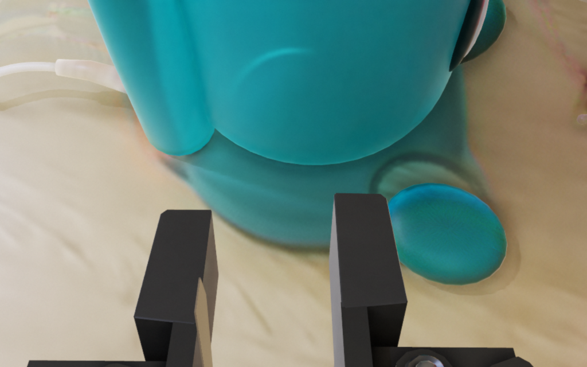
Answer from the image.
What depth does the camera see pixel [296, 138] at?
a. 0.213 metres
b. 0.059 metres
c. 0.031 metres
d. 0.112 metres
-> a
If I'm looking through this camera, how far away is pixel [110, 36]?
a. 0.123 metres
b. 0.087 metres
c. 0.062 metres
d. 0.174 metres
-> d
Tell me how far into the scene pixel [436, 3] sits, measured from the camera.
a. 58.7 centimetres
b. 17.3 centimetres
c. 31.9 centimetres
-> b
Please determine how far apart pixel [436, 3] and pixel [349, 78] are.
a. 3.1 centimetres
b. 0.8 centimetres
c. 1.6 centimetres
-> a
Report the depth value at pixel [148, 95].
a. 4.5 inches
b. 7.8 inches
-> b
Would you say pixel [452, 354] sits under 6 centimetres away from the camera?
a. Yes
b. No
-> b
